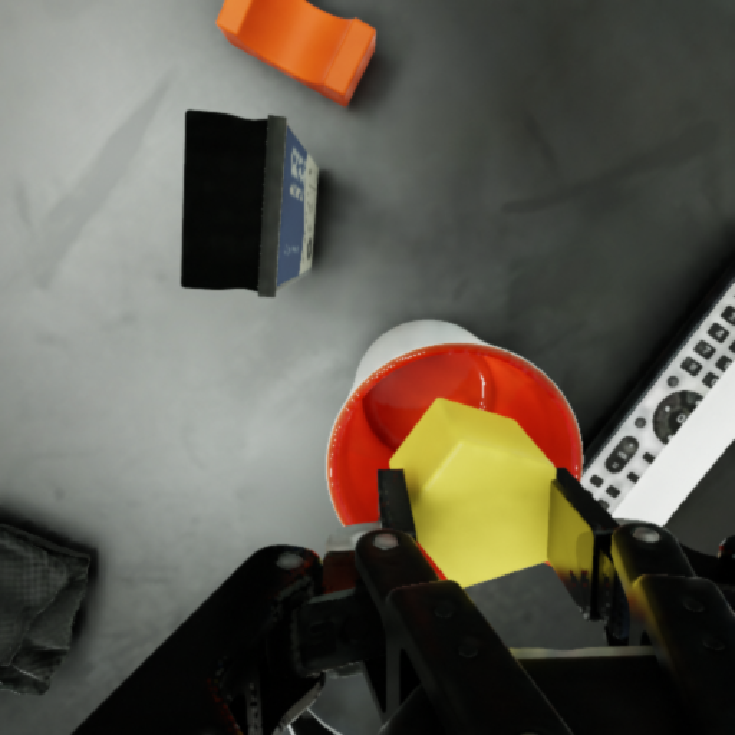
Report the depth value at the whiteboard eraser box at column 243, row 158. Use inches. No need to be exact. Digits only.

7

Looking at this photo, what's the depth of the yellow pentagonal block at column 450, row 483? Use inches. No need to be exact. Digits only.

6

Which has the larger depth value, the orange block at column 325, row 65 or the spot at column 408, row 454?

orange block at column 325, row 65

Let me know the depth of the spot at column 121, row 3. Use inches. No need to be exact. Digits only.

11

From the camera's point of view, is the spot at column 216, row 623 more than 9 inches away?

Nope

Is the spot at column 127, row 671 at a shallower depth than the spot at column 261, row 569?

Nope

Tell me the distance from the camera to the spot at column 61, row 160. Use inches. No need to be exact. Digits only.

12

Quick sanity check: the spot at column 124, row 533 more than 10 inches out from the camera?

Yep

